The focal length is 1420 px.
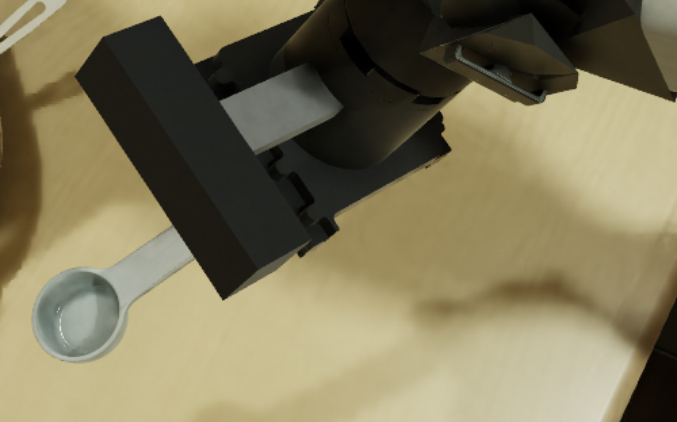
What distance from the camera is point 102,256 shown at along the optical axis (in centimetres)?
75.0

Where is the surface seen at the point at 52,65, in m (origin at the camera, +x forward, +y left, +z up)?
(0.762, 0.155, 0.079)

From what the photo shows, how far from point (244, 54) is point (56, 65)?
0.883 ft

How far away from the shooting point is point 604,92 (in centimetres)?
80.1

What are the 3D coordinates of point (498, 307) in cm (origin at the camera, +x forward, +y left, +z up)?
(77.3, -8.7, -5.3)

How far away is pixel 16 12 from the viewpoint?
2.342 feet

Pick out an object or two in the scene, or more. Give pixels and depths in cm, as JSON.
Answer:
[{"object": "scoop", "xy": [92, 326], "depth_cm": 63.1}]

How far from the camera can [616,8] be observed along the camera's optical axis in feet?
1.198

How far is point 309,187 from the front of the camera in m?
0.509

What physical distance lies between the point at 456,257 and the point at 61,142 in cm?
22.2

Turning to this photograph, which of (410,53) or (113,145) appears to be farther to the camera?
(113,145)

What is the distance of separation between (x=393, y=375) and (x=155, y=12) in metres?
0.236

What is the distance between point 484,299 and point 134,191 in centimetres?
19.8

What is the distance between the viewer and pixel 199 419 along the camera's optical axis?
74.3cm

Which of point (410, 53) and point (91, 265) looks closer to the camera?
point (410, 53)

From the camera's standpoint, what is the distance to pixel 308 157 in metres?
0.515

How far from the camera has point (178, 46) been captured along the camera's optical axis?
0.465 metres
